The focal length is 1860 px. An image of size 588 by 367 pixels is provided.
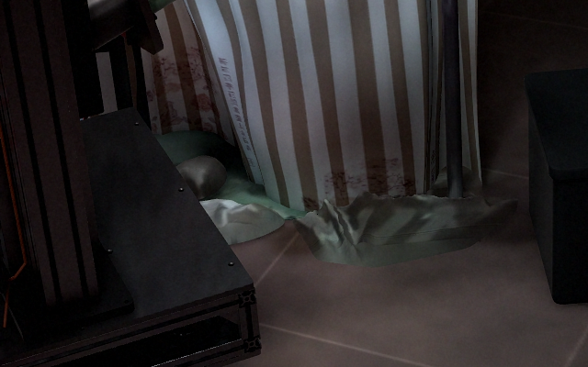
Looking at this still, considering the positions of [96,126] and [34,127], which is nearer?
[34,127]

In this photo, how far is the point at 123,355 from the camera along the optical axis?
111.78 inches

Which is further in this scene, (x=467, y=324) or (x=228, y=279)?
(x=467, y=324)

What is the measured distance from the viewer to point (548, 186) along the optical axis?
10.454 ft

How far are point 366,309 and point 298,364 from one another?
0.19 m

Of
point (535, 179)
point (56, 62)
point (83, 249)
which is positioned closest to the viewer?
point (56, 62)

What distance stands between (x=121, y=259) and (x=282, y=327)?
1.697 ft

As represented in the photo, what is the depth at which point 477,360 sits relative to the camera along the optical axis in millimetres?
3154

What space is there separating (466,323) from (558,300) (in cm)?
16.8

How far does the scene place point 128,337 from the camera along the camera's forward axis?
2.72 m

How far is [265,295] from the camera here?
10.987 ft

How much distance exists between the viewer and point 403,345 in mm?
3201

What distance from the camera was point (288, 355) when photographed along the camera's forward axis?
10.504 ft

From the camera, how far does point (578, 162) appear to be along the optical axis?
10.186ft

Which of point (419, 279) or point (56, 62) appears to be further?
point (419, 279)

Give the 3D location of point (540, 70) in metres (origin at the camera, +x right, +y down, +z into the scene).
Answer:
(0.524, -0.241, 3.942)

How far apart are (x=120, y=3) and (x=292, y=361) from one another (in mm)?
748

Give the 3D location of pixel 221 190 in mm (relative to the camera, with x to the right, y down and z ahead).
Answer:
(-141, 14, 3640)

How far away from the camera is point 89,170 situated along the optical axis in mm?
3050

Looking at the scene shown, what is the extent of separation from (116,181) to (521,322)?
0.76 meters

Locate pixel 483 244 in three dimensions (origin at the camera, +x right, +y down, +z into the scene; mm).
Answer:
(351, 113, 3431)

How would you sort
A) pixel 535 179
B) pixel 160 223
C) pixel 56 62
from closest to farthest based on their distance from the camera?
pixel 56 62, pixel 160 223, pixel 535 179

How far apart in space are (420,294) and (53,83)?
1.03 metres
